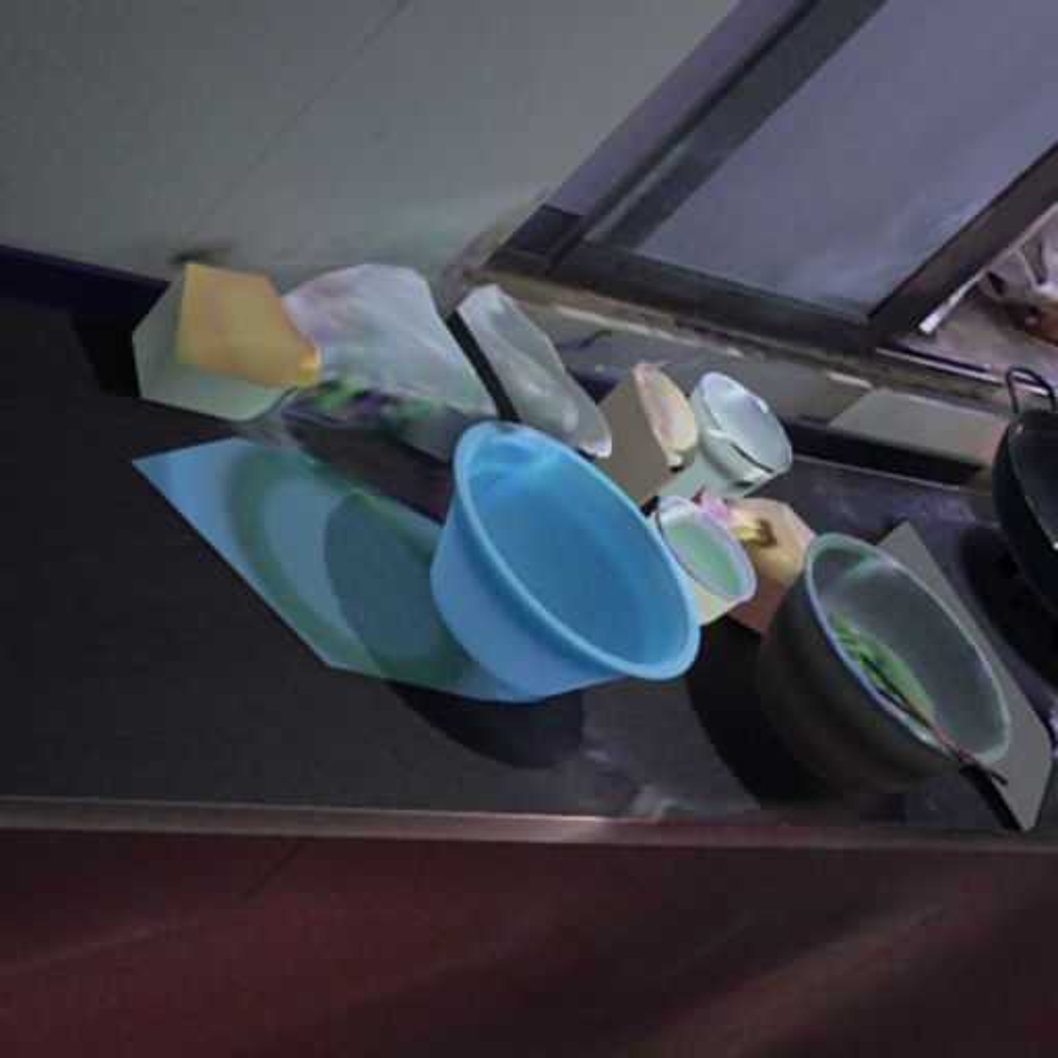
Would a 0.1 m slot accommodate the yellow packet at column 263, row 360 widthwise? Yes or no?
no
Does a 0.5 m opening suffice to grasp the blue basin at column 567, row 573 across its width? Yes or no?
yes
